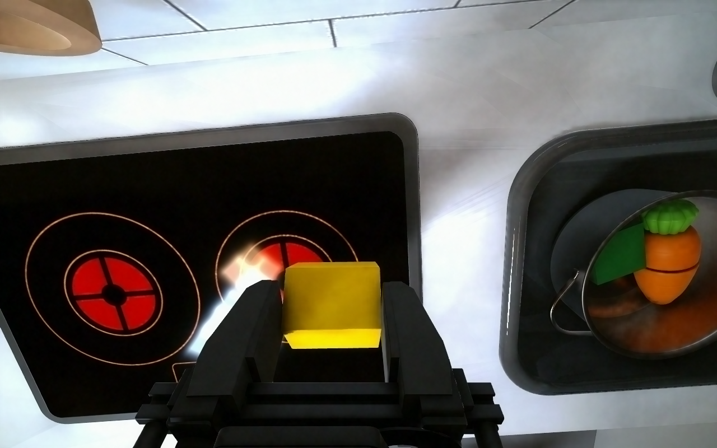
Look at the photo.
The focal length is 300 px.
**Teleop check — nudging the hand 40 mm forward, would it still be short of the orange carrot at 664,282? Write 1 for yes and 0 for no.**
1

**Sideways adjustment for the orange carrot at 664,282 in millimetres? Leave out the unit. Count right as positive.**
+235

